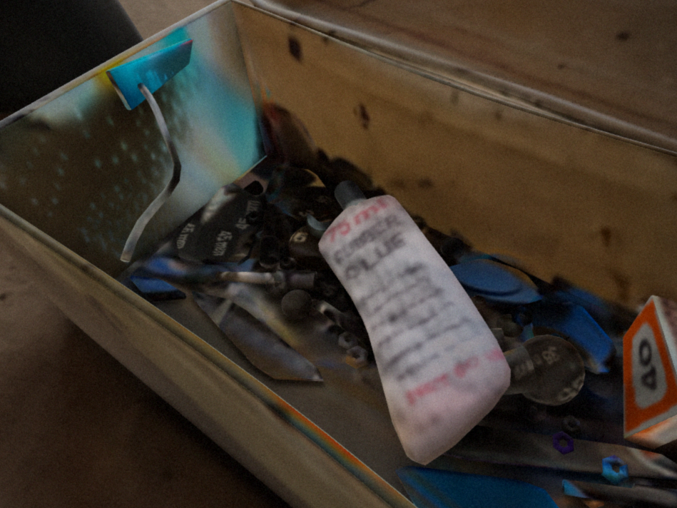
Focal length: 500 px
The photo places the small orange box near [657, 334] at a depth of 21.8 cm.
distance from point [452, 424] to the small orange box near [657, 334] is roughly 11.1 cm
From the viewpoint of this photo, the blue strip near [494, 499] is 19.9 cm away.
